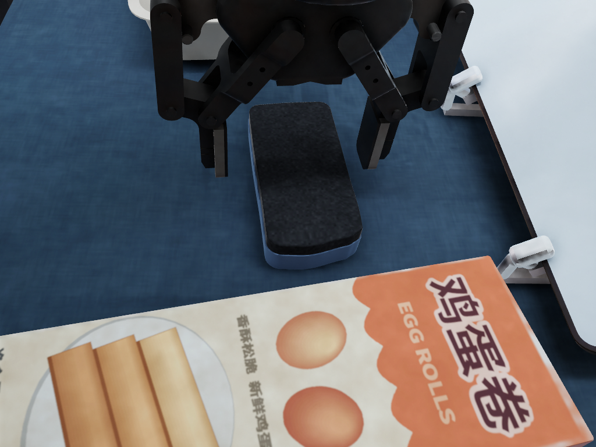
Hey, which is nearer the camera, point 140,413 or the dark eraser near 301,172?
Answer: Point 140,413.
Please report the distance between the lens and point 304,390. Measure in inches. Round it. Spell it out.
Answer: Eight inches.
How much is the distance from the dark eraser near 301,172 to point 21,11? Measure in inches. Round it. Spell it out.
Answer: Eleven inches.
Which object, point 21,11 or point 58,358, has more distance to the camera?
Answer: Point 21,11.
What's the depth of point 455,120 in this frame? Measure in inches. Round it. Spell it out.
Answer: Fifteen inches.
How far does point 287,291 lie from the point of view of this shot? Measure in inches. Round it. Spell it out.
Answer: Nine inches.
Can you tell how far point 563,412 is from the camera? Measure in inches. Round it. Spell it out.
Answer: Eight inches.
